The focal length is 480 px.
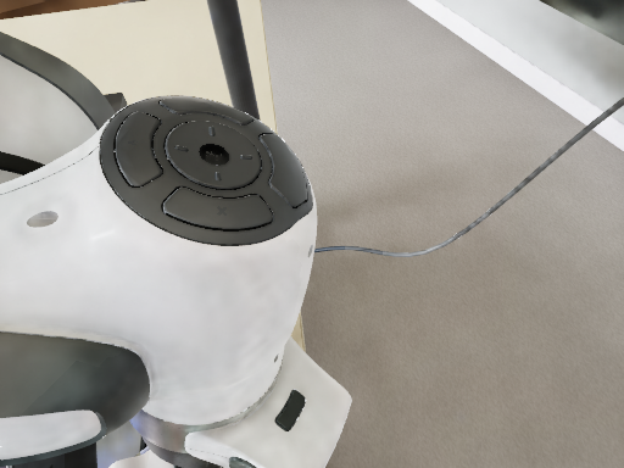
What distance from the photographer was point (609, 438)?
1.173m

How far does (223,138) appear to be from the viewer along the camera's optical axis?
163 millimetres

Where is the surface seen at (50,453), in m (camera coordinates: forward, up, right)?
(0.179, -0.082, -0.097)

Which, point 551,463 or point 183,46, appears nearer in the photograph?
point 183,46

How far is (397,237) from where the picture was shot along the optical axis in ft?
5.208

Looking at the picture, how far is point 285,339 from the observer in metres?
0.204

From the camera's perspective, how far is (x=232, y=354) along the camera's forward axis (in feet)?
0.577

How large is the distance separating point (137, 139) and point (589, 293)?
1.549m

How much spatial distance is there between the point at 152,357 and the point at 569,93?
2066 mm

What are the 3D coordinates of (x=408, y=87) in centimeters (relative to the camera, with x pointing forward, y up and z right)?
(207.1, 63.1, 41.6)

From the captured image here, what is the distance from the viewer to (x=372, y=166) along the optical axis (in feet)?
5.888

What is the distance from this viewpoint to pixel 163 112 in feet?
0.523

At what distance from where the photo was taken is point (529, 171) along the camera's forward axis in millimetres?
1725

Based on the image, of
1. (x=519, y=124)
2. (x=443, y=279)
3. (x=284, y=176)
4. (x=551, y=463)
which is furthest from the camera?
(x=519, y=124)

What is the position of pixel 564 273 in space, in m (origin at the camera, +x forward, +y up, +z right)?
(1.460, -0.120, 0.766)

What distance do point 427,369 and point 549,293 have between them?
0.449 metres

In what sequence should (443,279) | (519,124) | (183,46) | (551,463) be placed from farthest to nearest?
(519,124) → (443,279) → (551,463) → (183,46)

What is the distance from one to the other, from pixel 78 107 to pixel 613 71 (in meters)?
1.918

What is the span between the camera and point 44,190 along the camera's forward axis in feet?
0.479

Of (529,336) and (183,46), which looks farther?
(529,336)

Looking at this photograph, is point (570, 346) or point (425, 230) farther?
point (425, 230)

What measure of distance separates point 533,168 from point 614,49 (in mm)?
466

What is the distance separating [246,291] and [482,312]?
1.366m
